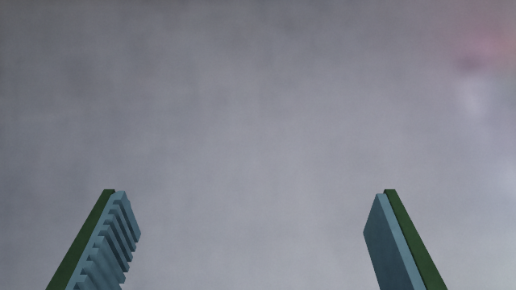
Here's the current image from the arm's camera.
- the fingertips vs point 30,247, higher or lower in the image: higher
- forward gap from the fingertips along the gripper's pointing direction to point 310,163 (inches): 11.5
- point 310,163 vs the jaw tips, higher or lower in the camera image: higher
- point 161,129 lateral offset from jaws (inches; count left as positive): +5.9
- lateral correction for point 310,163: right
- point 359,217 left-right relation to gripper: right
